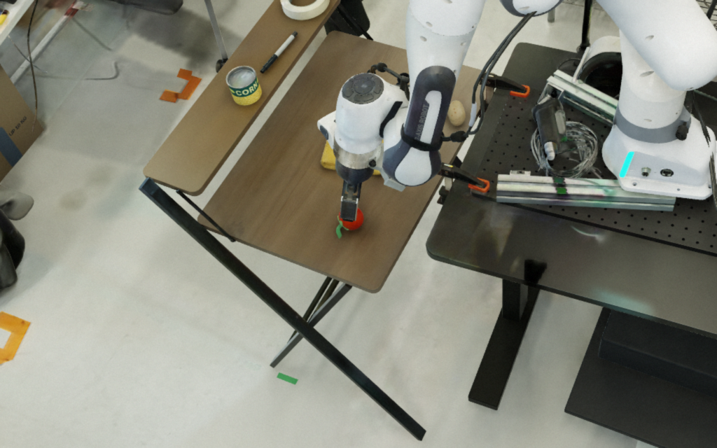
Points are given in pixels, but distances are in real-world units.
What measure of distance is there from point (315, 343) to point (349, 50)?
711 millimetres

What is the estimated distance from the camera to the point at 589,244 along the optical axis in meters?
1.662

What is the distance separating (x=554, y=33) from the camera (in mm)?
3064

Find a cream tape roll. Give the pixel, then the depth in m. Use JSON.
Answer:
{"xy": [304, 15], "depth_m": 2.018}

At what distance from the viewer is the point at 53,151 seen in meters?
3.069

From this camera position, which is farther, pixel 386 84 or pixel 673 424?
pixel 673 424

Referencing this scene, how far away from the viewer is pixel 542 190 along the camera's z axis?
1.679 m

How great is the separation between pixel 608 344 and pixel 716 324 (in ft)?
1.881

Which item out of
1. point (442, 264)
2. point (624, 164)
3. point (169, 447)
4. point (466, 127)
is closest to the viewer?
point (624, 164)

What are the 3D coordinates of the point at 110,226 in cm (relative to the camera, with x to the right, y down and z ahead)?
(-80.3, 0.8, 284.1)

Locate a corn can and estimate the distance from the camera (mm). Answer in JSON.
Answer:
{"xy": [243, 76], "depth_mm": 1886}

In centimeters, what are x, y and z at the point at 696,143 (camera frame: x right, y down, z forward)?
(60.8, -14.4, 158.1)

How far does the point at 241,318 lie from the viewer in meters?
2.574

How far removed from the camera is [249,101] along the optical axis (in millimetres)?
1895

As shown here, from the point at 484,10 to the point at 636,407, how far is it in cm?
163.6

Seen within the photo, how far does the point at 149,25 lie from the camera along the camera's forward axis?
3.384 metres

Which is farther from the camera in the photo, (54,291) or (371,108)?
(54,291)

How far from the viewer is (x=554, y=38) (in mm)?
3051

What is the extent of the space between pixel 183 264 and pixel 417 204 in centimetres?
110.4
